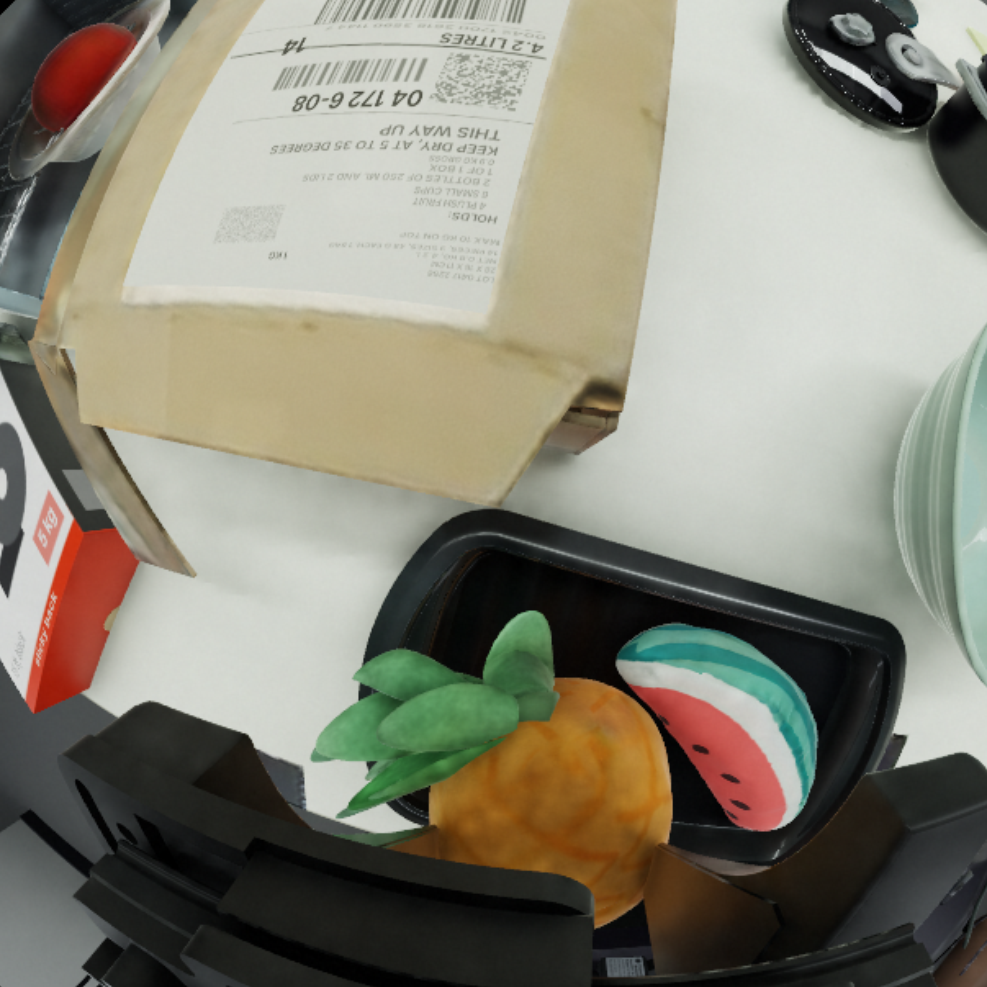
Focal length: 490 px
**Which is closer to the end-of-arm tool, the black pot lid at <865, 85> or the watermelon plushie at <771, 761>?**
watermelon plushie

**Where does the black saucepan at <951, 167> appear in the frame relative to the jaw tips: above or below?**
above

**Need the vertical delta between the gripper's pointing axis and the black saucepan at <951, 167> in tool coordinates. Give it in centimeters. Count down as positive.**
-30.2

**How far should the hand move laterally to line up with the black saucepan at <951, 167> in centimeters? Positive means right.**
+24.8

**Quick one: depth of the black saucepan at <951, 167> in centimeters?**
15.8

